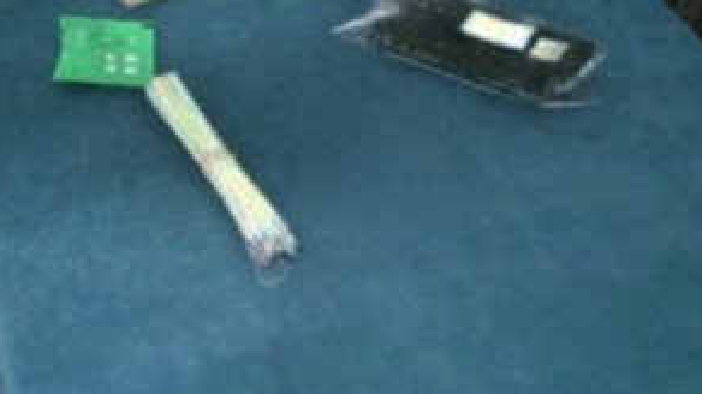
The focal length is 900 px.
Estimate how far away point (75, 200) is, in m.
0.703
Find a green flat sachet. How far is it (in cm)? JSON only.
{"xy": [109, 51], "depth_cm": 80.7}
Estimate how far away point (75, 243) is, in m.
0.675
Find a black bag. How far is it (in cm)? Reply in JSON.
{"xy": [482, 58], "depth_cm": 79.6}
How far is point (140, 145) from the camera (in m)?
0.745
